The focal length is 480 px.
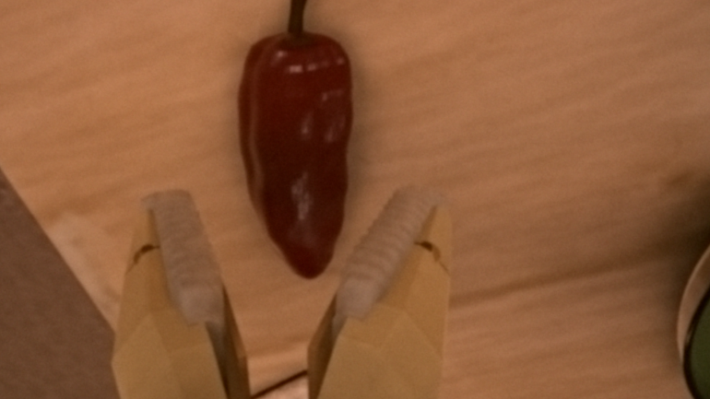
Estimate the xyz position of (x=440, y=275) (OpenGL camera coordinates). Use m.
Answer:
(0.021, -0.019, -0.125)

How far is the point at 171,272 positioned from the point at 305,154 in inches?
4.33

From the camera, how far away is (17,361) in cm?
89.1

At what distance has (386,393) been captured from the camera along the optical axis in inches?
3.57

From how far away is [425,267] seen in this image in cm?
11.9

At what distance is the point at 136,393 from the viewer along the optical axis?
0.294ft

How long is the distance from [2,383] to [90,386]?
0.172 m

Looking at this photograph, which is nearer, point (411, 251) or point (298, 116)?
point (411, 251)

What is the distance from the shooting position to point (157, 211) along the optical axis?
143mm

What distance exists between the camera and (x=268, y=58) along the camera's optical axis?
0.190m

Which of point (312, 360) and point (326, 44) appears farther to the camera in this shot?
point (326, 44)

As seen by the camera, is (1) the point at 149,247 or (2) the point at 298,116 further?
(2) the point at 298,116

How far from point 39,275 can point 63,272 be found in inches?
1.68

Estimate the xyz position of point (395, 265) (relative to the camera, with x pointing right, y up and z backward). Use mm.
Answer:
(9, -15, -112)

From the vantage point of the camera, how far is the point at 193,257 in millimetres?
111

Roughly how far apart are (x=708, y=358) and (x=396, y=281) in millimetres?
287

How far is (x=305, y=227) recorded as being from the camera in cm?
23.1
